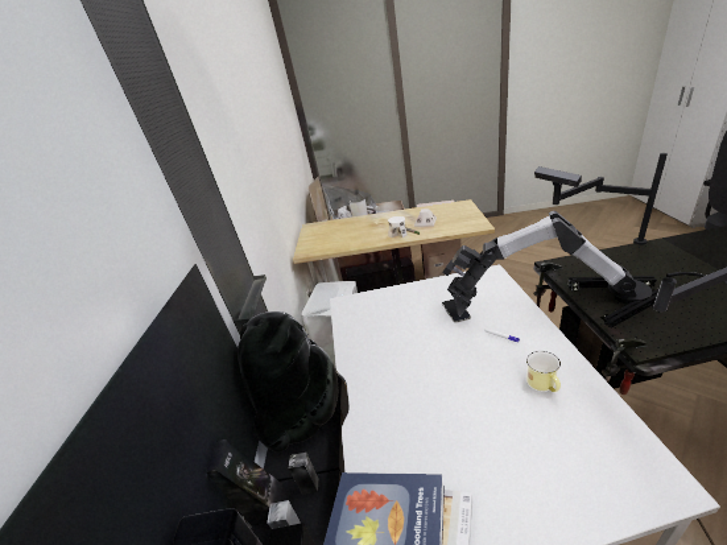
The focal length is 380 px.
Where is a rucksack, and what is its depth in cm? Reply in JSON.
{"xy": [296, 411], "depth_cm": 123.4}
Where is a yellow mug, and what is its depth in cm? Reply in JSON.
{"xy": [544, 374], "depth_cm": 108.1}
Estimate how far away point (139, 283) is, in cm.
81.8
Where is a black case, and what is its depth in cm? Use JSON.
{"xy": [211, 541], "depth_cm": 75.1}
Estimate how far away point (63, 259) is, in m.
0.636
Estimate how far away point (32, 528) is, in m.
0.508
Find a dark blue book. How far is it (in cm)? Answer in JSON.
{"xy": [381, 539], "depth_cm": 76.2}
